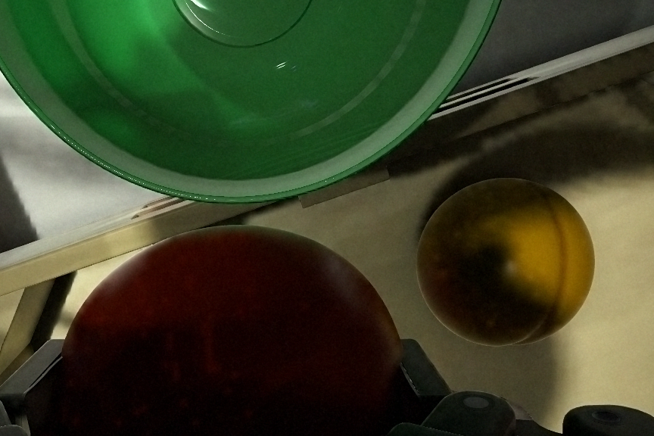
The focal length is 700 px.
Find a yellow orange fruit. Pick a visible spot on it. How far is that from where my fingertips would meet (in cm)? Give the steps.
Where the fingertips would meet: at (234, 368), depth ≈ 16.5 cm
Yellow orange fruit: at (475, 274), depth ≈ 22.8 cm
Ahead = object depth − fingertip depth = 22.8 − 16.5 = 6.3 cm
Right of the fingertips ≈ 7.5 cm
Down from the fingertips ≈ -1.7 cm
Total distance = √(ahead² + right² + down²) = √(6.3² + 7.5² + (-1.7)²) = 9.9 cm
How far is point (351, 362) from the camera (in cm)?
12.5
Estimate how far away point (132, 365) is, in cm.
12.2
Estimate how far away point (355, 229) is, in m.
0.279
